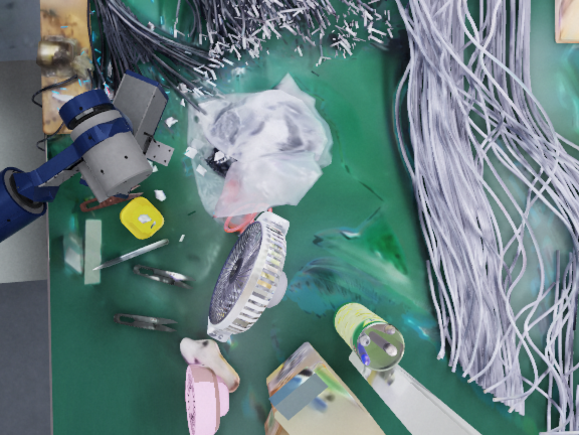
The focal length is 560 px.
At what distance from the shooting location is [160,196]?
948 mm

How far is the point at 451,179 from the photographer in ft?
3.145

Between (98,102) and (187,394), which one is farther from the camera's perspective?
(187,394)

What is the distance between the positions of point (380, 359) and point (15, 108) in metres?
1.033

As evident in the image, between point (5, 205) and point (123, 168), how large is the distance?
12.8 cm

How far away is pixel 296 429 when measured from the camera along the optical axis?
769mm

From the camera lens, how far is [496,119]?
0.959 m

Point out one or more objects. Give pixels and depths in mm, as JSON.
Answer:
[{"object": "white desk fan", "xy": [246, 286], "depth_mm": 743}, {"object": "clear plastic bag", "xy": [277, 136], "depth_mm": 942}, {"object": "small pink fan", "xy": [203, 385], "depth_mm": 812}]

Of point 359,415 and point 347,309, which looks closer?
point 359,415

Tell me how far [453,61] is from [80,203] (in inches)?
26.43

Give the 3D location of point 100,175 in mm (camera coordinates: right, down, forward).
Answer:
(-185, -41, 549)

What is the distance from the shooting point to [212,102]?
958 millimetres

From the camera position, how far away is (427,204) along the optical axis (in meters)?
0.970

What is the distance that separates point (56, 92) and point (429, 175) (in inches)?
25.18

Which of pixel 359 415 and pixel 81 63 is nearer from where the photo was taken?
pixel 359 415

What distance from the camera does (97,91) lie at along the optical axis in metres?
0.555

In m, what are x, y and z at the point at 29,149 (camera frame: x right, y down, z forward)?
(-0.607, -0.158, 1.316)

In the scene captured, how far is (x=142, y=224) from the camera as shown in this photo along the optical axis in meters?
0.944
